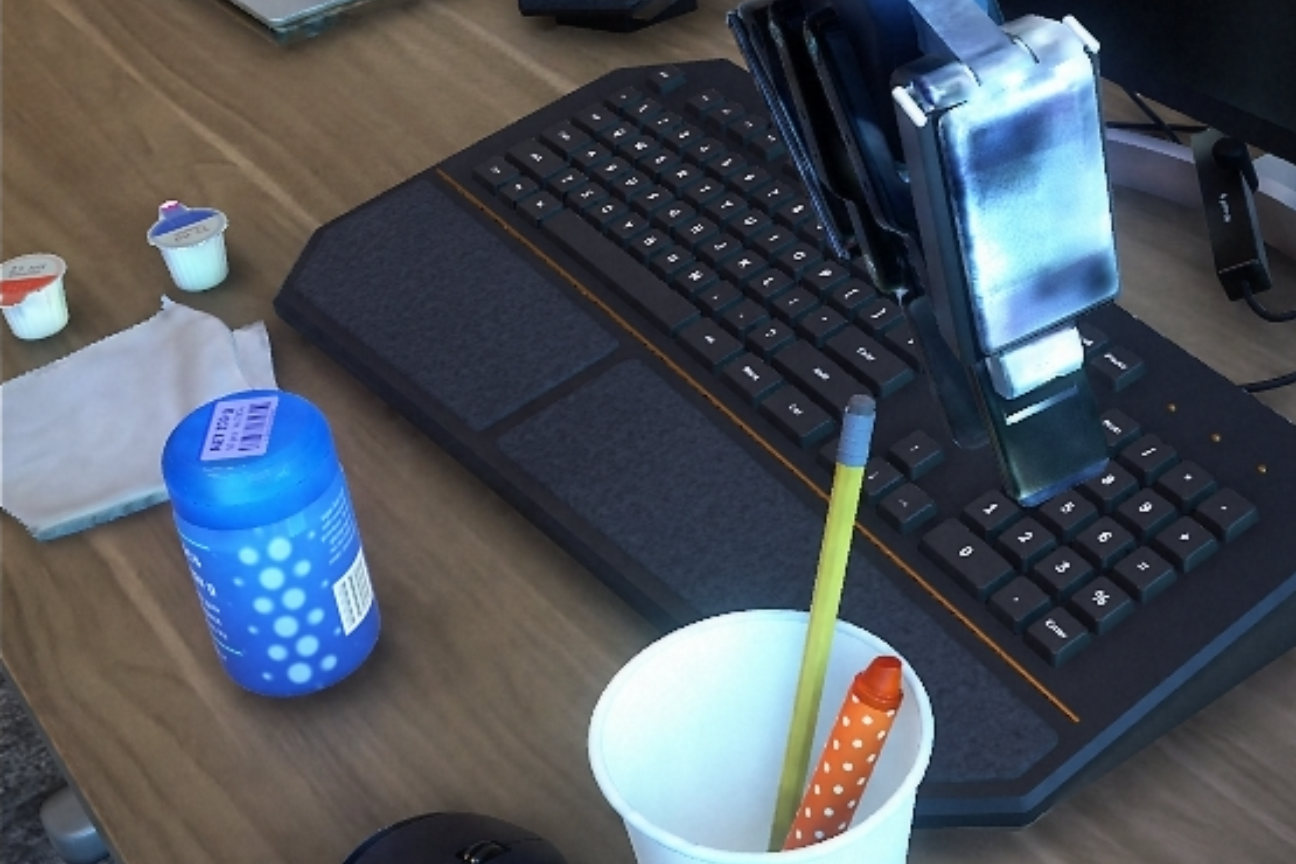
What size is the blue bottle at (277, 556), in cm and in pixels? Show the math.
Real size ≈ 10.8 cm
Edge pixels: (228, 394), (319, 691)
Apparent size = sqrt((319 - 228)^2 + (691 - 394)^2) = 311 px
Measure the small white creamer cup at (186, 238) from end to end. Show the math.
Real size ≈ 4.2 cm
Edge pixels: (185, 208), (189, 291)
Apparent size = sqrt((189 - 185)^2 + (291 - 208)^2) = 83 px
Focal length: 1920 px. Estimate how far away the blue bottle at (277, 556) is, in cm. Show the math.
Distance = focal length * real size / apparent size = 1920 * 10.8 / 311 = 66.7 cm
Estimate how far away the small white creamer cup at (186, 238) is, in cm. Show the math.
Distance = focal length * real size / apparent size = 1920 * 4.2 / 83 = 97.2 cm
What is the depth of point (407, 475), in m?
0.779
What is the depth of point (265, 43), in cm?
114.9
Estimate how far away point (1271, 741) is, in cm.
62.1
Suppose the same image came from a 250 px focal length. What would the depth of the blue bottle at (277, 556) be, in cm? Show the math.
Distance = focal length * real size / apparent size = 250 * 10.8 / 311 = 8.7 cm
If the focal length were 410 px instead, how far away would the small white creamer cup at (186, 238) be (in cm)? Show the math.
Distance = focal length * real size / apparent size = 410 * 4.2 / 83 = 20.7 cm
